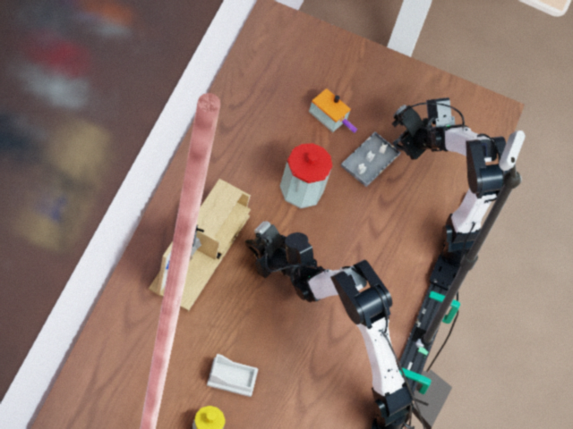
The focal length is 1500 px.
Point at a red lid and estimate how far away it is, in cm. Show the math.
Pixel: (312, 165)
Edge pixels: (291, 154), (330, 170)
Span in pixels = sqrt((330 - 291)**2 + (170 - 154)**2) = 42 px
Real span ~ 10.8 cm
Distance = focal length * real span / span in pixels = 1500 * 10.8 / 42 = 385.7 cm
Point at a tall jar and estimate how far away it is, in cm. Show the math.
Pixel: (296, 190)
Edge pixels: (282, 179), (322, 194)
Span in pixels = sqrt((322 - 282)**2 + (194 - 179)**2) = 43 px
Real span ~ 11.1 cm
Distance = focal length * real span / span in pixels = 1500 * 11.1 / 43 = 387.2 cm
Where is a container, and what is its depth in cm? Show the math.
Pixel: (330, 116)
Edge pixels: (316, 97), (341, 118)
Span in pixels = sqrt((341 - 316)**2 + (118 - 97)**2) = 33 px
Real span ~ 9.0 cm
Distance = focal length * real span / span in pixels = 1500 * 9.0 / 33 = 409.1 cm
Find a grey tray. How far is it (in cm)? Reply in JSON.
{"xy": [372, 152], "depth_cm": 398.8}
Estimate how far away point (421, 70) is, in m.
4.148
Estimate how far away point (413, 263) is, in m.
3.847
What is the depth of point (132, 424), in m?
3.523
